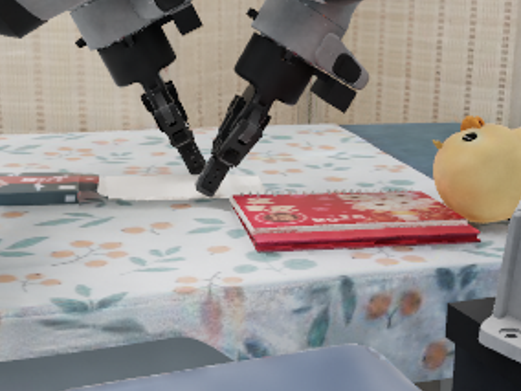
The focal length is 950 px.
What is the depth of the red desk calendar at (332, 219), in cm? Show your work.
Actual size ≈ 21.6 cm
Edge pixels: (240, 222), (464, 217)
Apparent size = sqrt((464 - 240)^2 + (222 - 217)^2) = 224 px
Depth = focal length * actual size / apparent size = 950 * 21.6 / 224 = 91.6 cm
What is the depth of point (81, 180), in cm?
101.3
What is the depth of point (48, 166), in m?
1.159
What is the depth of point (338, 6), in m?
0.937
